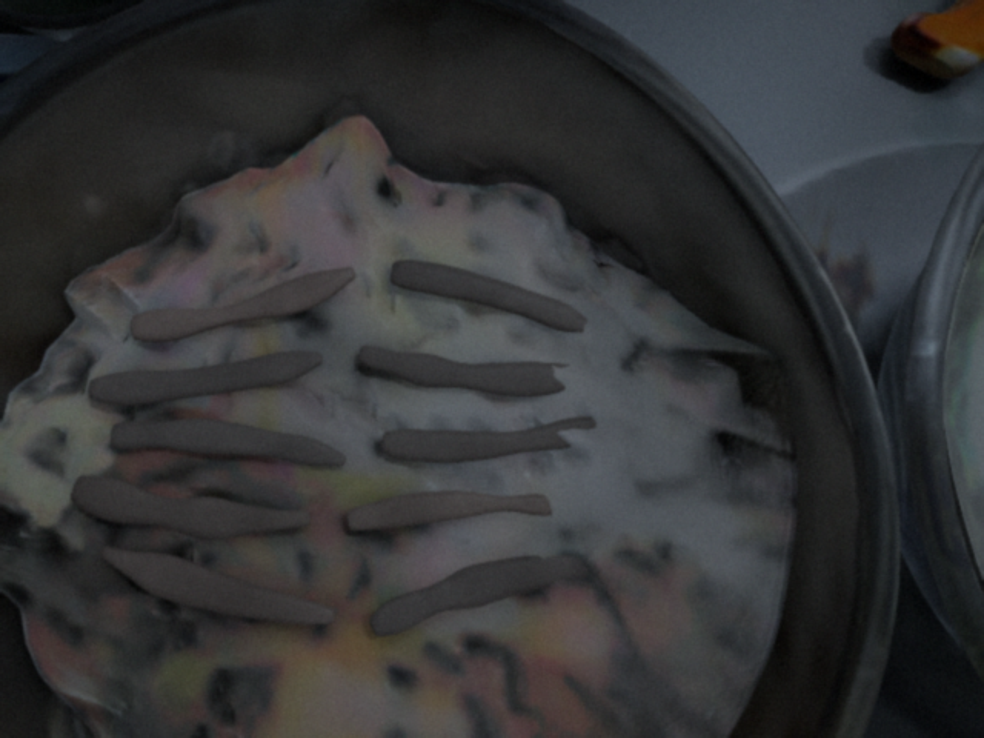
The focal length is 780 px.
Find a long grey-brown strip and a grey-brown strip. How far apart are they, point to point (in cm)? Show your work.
Long grey-brown strip: pixel (480, 440), depth: about 30.9 cm
Grey-brown strip: pixel (446, 500), depth: about 30.4 cm
Offset across the image: about 2.6 cm
Depth offset = 30.9 - 30.4 = 0.5 cm
Straight-line distance = sqrt(offset across the image^2 + depth offset^2) = sqrt(2.6^2 + 0.5^2) = 2.6 cm
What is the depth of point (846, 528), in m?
0.244
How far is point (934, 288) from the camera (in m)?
0.241
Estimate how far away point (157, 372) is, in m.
0.310
